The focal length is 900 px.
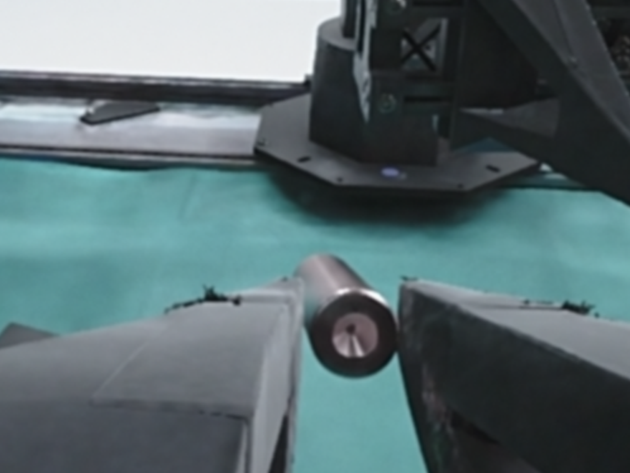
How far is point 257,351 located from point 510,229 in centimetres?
56.1

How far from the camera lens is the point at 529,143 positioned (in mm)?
237

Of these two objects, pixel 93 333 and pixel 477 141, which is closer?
pixel 93 333

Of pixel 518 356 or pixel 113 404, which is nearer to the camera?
pixel 113 404

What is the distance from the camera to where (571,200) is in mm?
635

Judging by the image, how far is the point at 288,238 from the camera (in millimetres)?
587

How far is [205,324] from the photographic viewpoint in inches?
3.12

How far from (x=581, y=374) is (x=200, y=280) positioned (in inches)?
18.88

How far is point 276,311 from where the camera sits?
89 mm

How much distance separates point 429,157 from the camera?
0.620 meters

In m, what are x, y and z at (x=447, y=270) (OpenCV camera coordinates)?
(0.081, 0.021, 0.559)

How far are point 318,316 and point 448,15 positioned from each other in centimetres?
16.0

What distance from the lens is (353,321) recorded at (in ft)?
0.399

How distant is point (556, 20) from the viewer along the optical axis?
22.7 centimetres

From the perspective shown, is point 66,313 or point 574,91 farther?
point 66,313

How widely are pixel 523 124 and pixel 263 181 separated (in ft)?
1.349

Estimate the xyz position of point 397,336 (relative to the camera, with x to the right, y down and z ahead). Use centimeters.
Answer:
(1.1, 1.3, 11.9)
